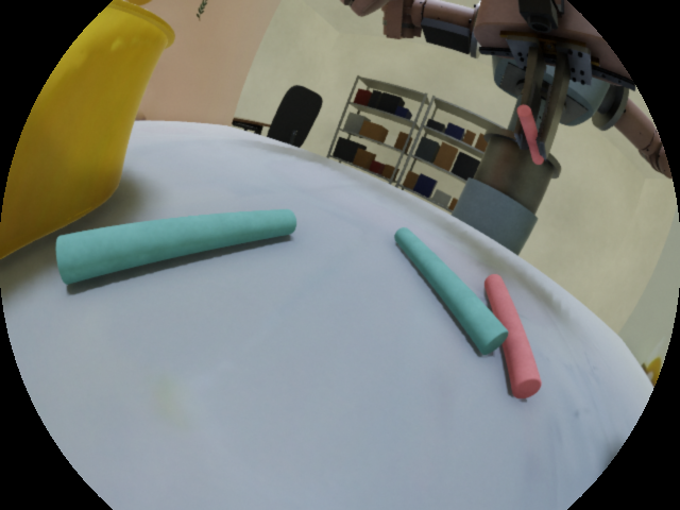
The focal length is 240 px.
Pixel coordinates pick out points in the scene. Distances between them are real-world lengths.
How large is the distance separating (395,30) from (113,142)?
64.0cm

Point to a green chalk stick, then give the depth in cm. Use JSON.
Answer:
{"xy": [77, 253], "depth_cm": 2.6}

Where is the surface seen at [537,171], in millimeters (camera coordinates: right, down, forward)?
(354, -150, 299)

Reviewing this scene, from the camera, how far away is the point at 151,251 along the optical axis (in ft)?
0.136

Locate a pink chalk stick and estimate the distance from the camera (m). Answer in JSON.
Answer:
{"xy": [528, 130], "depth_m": 0.096}

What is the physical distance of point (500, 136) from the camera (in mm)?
328

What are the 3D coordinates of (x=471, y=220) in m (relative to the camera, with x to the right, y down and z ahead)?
(0.244, -0.064, 0.387)

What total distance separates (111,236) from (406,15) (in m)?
0.688

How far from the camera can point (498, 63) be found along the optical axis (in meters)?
0.283

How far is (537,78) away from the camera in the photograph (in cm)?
9.2

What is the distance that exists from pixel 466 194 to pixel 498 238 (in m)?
0.107

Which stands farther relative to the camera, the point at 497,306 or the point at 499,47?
the point at 499,47

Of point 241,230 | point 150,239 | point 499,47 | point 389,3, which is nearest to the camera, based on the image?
point 150,239

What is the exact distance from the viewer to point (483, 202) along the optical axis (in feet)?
1.194

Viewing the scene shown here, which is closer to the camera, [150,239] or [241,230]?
[150,239]

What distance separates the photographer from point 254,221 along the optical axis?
6.6 cm

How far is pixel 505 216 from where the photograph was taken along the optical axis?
1.118ft

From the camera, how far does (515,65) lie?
0.827 ft

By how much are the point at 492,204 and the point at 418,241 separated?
1.160 ft
